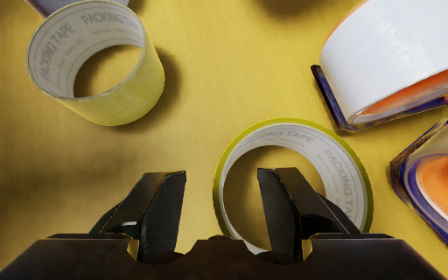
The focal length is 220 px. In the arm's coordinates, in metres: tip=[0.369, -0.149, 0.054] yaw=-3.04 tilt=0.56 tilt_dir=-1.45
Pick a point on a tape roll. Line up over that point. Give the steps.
Tape roll: at (141, 91)
Spot straight below the gripper: (224, 186)
Error right in the picture: about -0.059 m
Error up in the picture: about 0.065 m
Picture right, in the arm's axes = (cos(yaw), sin(yaw)) = (cos(-3.04), sin(-3.04)) = (-0.995, -0.101)
Picture up, in the arm's axes = (-sin(yaw), cos(yaw)) = (0.101, -0.995)
Move = error right * picture right + error up * picture up = -0.059 * (-0.995, -0.101) + 0.065 * (0.101, -0.995) = (0.065, -0.059) m
Target = tip + move = (0.369, -0.149) + (0.065, -0.059) = (0.434, -0.208) m
Length of the move = sqrt(0.065^2 + (-0.059)^2) = 0.088 m
Already lined up (within 0.02 m)? 0.088 >= 0.02, so no
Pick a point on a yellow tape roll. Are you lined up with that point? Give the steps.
Yellow tape roll: at (331, 162)
Spot straight below the gripper: (224, 186)
Error right in the picture: about 0.070 m
Error up in the picture: about 0.014 m
Picture right, in the arm's axes = (cos(yaw), sin(yaw)) = (cos(-3.04), sin(-3.04)) = (-0.995, -0.101)
Picture up, in the arm's axes = (-sin(yaw), cos(yaw)) = (0.101, -0.995)
Move = error right * picture right + error up * picture up = 0.070 * (-0.995, -0.101) + 0.014 * (0.101, -0.995) = (-0.068, -0.021) m
Target = tip + move = (0.369, -0.149) + (-0.068, -0.021) = (0.301, -0.170) m
Length of the move = sqrt((-0.068)^2 + (-0.021)^2) = 0.071 m
Lined up (within 0.02 m)? 0.071 >= 0.02, so no
